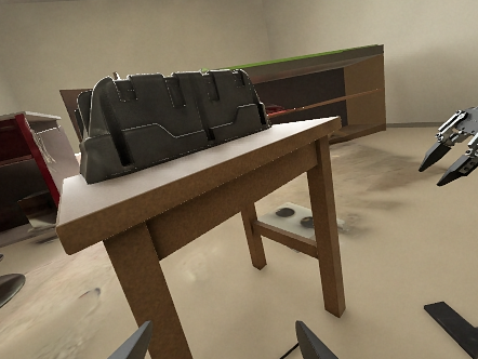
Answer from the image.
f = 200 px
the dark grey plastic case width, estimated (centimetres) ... 13.1
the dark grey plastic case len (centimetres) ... 32.0
